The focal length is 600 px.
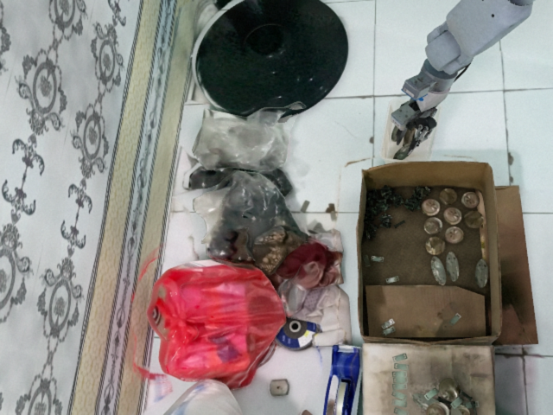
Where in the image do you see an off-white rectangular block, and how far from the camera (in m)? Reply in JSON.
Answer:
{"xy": [467, 365], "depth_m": 1.172}

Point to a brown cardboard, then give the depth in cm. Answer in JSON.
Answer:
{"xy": [505, 240], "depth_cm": 135.4}

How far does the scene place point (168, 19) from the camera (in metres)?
1.594

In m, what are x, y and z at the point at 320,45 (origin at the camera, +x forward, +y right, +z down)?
(1.612, 0.118, -0.437)

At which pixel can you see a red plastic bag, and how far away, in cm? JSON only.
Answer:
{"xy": [224, 311], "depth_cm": 130.1}

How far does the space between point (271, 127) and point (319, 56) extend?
255 mm

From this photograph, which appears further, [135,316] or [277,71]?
[277,71]

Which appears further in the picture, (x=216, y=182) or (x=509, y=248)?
(x=216, y=182)

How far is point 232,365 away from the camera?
1.274 m

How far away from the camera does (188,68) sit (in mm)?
1711

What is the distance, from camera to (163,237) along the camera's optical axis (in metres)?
1.506

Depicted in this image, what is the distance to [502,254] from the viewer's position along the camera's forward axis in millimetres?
1344

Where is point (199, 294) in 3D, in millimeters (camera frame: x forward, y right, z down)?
(1293, -167, 188)

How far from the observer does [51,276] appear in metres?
1.030

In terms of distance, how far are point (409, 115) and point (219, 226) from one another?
1.691 ft

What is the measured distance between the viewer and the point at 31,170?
979mm

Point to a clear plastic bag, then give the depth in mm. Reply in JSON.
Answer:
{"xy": [223, 131], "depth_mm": 1493}

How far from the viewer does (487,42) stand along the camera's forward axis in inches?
42.49

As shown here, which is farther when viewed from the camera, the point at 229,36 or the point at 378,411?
the point at 229,36

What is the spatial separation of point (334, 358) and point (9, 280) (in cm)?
67.5

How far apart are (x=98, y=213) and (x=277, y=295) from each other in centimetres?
43.9
